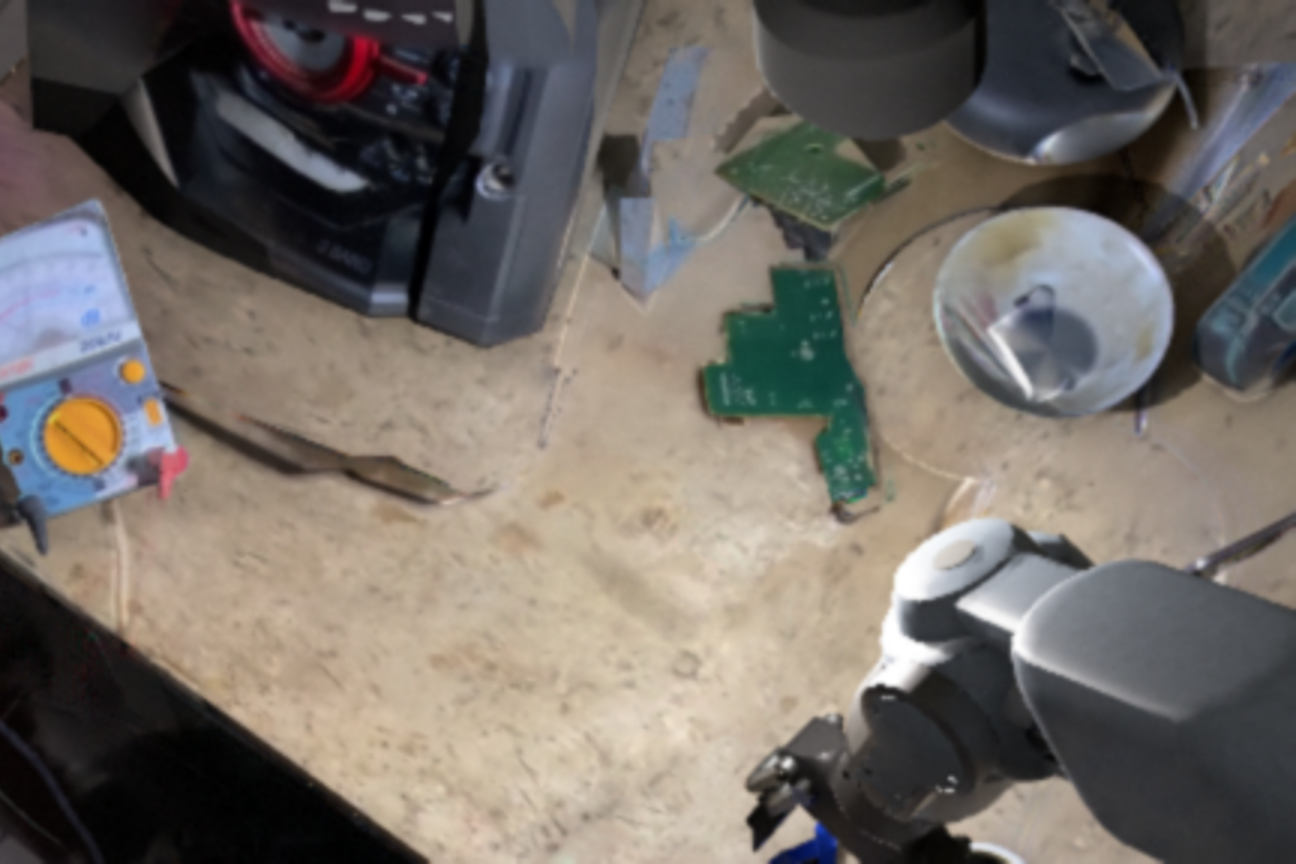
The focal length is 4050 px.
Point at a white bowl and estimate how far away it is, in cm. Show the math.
Position in the image: (1027, 301)
Edges: (933, 312), (1175, 312)
Apparent size = 1175 − 933 = 242 px
Actual size ≈ 11.6 cm
Distance = focal length × actual size / apparent size = 4050 × 11.6 / 242 = 194.1 cm
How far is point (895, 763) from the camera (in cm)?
159.7
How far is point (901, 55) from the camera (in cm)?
167.8
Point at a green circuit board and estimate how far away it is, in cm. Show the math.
Position in the image: (772, 370)
Edges: (711, 412), (857, 375)
Apparent size = √((857 − 711)² + (412 − 375)²) = 151 px
Actual size ≈ 7.8 cm
Distance = focal length × actual size / apparent size = 4050 × 7.8 / 151 = 209.2 cm
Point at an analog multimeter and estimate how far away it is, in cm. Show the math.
Position in the image: (103, 424)
Edges: (12, 231), (114, 497)
Apparent size = √((114 − 12)² + (497 − 231)²) = 285 px
Actual size ≈ 13.9 cm
Distance = focal length × actual size / apparent size = 4050 × 13.9 / 285 = 197.5 cm
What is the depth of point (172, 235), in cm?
207.8
